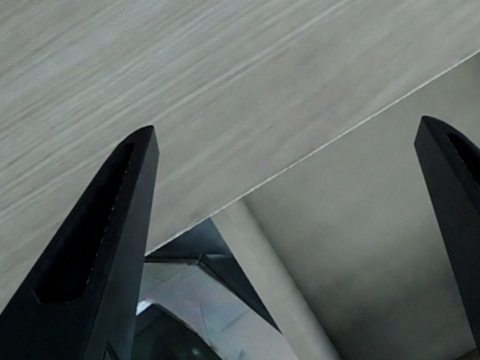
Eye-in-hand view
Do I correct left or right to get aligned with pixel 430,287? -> right
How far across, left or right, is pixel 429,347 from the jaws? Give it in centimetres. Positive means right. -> 14.1
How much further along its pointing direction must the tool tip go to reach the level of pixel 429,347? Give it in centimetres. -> 10.4
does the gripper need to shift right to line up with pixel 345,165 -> Yes.
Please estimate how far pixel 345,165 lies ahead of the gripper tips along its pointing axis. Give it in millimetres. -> 205
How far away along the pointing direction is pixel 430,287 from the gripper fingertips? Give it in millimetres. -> 135
